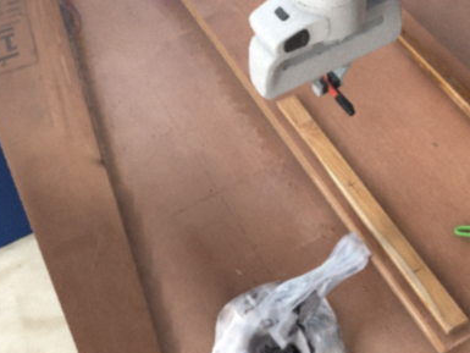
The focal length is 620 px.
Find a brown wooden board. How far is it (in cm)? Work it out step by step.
Position in the image: (26, 83)
Opposite edges: (2, 149), (92, 116)
Apparent span = sqrt((92 - 2)^2 + (149 - 116)^2) = 96 px
True span: about 15.0 cm
Distance from the camera = focal length * true span / apparent span = 620 * 15.0 / 96 = 96.9 cm
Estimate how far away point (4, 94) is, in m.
1.052
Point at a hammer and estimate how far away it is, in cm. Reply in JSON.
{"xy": [430, 62], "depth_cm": 95.1}
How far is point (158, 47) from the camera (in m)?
1.111
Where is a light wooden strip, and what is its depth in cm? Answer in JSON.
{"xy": [376, 226], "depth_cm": 81.1}
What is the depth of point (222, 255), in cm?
86.5
